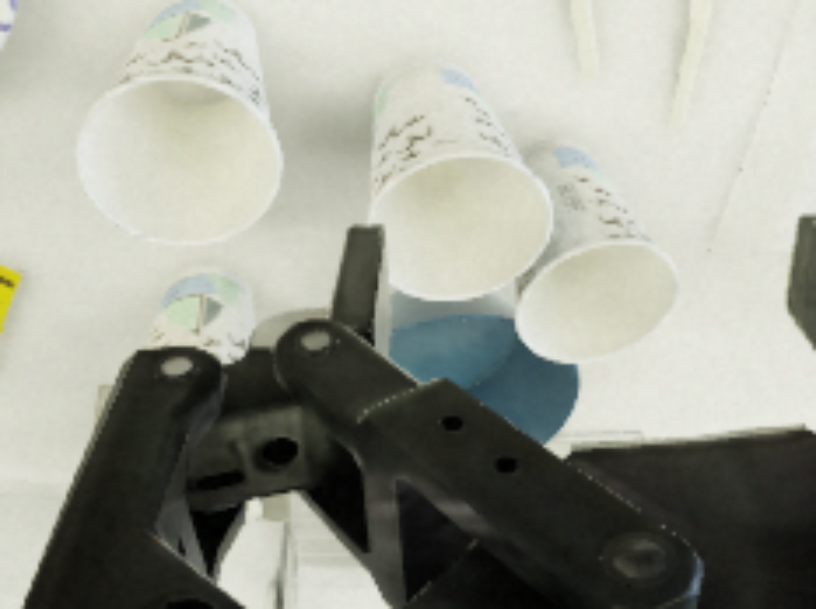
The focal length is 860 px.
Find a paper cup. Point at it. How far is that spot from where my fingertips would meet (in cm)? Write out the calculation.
Where the fingertips would meet: pixel (587, 241), depth ~ 17.0 cm
Paper cup: pixel (471, 243), depth ~ 44.5 cm
Ahead = object depth - fingertip depth = 44.5 - 17.0 = 27.5 cm
Right of the fingertips ~ -2.1 cm
Down from the fingertips ~ 2.0 cm
Straight-line distance = sqrt(ahead**2 + right**2 + down**2) = sqrt(27.5**2 + (-2.1)**2 + 2.0**2) = 27.7 cm
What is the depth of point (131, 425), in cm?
9.4
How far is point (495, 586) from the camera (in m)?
0.077
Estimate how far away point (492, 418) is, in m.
0.090
